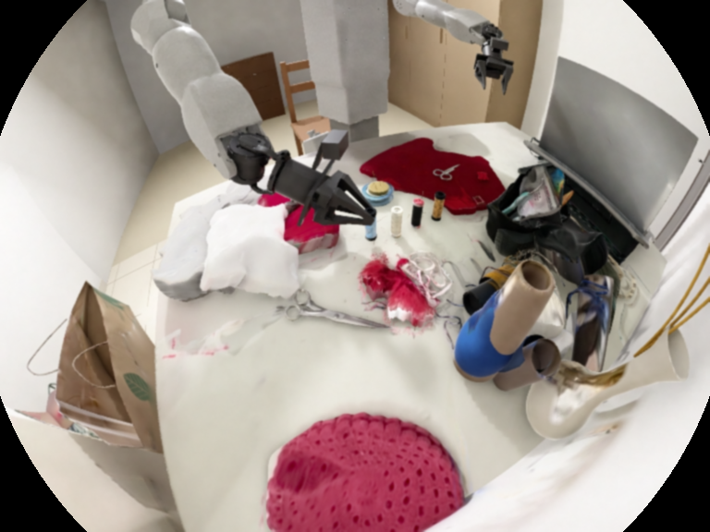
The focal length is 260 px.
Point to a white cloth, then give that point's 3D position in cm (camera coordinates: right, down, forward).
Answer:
(243, 265), at (-16.4, -0.1, 36.1)

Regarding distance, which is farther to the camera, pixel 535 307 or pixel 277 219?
pixel 277 219

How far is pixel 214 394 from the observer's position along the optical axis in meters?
0.294

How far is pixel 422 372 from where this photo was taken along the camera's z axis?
30.3 cm

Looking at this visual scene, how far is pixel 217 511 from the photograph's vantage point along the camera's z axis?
190mm

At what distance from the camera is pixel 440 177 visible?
1.766ft

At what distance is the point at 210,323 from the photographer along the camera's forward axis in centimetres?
36.4

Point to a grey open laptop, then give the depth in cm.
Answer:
[598, 147], 34.0 cm

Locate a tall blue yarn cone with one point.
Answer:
[534,283]

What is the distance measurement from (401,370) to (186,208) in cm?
63.1

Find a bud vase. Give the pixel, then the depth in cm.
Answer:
(580, 390), 17.1 cm

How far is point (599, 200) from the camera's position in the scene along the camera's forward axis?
1.192 ft

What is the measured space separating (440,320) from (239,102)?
1.451 feet

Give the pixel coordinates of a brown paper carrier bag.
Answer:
[103,378]

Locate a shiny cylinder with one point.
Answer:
[600, 296]

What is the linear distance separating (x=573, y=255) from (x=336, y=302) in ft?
1.146

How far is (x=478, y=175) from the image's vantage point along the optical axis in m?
0.534

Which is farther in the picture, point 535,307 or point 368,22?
point 368,22

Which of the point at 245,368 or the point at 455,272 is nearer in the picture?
the point at 245,368

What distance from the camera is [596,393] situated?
0.489ft

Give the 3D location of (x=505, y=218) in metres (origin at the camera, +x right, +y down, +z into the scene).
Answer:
(0.230, -0.073, 0.349)

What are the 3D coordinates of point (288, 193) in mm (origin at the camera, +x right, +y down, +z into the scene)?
(-96, -105, 359)

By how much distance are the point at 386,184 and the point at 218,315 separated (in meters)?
0.396
